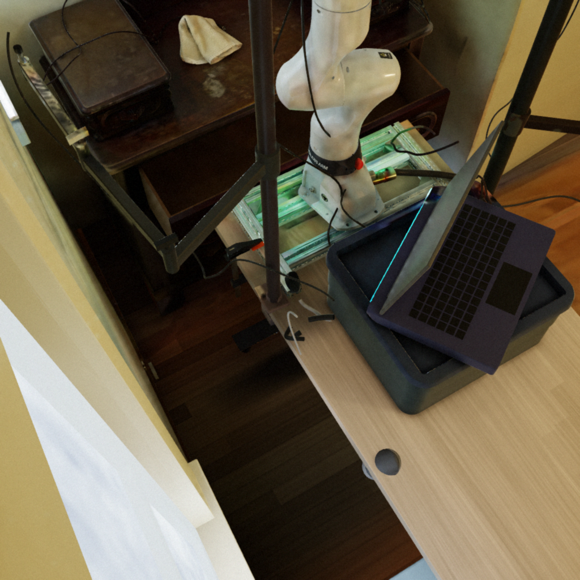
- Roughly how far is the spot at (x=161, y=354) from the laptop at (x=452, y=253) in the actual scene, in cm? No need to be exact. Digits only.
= 134
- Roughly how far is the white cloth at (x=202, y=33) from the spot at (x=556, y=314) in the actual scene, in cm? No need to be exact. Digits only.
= 122
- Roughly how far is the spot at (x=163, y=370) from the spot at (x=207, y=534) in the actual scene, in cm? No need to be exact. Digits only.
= 95
